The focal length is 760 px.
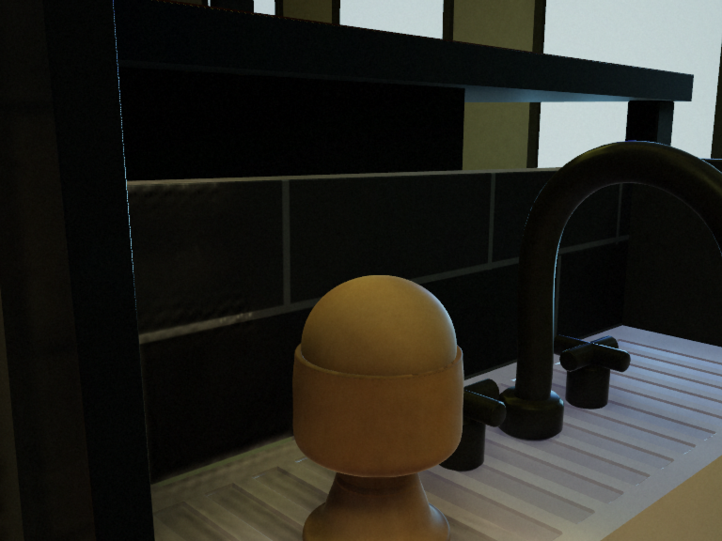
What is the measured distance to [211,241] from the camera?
249 mm

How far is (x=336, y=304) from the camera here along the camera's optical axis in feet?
0.646

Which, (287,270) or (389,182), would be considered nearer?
(287,270)

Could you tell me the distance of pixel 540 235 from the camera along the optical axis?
272mm

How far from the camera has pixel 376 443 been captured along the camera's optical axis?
0.619 feet

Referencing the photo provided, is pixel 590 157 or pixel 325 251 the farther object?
pixel 325 251

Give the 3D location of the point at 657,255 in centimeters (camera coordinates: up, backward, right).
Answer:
(0.8, -42.5, 16.9)

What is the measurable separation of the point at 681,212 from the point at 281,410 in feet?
0.847

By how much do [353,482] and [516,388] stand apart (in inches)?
4.11

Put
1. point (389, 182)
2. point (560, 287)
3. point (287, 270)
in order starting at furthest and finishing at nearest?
point (560, 287)
point (389, 182)
point (287, 270)

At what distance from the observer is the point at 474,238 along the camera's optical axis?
33.9cm

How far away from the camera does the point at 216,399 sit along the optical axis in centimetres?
25.9

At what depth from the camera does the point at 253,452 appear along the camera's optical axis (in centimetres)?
27.3

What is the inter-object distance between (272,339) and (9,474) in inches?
4.12

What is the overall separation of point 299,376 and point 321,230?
3.55 inches

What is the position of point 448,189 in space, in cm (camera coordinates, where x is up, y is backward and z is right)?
(3.5, -32.3, 3.8)

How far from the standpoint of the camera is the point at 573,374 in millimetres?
315
